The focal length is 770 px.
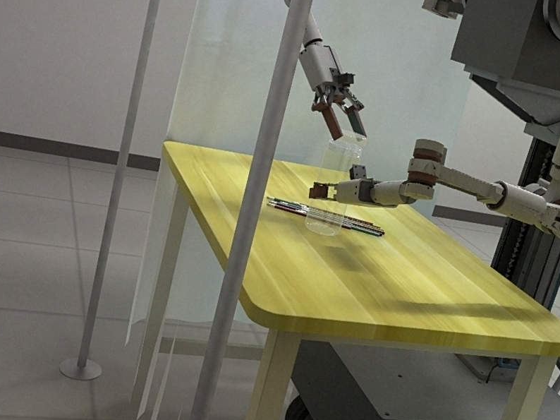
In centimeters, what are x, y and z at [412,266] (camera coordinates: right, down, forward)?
(25.0, 10.7, 145.3)

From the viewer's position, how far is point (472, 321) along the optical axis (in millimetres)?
1249

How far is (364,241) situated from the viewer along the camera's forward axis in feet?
5.03

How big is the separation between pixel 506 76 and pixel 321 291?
68.0 cm

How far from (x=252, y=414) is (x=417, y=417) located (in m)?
0.54

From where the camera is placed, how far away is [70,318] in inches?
99.96

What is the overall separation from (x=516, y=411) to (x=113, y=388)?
4.046ft

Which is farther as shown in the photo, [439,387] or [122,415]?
[122,415]

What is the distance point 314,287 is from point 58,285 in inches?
68.84

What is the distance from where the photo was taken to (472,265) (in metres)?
1.56

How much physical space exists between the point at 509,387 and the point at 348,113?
32.50 inches

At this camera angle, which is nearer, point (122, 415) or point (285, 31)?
point (285, 31)

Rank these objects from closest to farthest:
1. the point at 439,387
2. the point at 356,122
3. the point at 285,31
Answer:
the point at 285,31 → the point at 356,122 → the point at 439,387

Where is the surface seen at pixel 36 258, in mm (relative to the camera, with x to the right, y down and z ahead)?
(-919, 180, 2930)

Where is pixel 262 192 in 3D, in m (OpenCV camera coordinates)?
(-0.021, -0.022, 0.938)

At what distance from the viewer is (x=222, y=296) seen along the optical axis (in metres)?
0.97

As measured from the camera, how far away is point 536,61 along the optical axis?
1.56 m

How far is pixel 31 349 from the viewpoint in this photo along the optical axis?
2295mm

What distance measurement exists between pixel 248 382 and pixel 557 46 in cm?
139.0

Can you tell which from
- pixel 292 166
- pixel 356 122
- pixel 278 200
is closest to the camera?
pixel 356 122

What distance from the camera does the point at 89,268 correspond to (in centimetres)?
295.5

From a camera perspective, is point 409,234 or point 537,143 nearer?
point 409,234

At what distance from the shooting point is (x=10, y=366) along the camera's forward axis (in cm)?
218.2
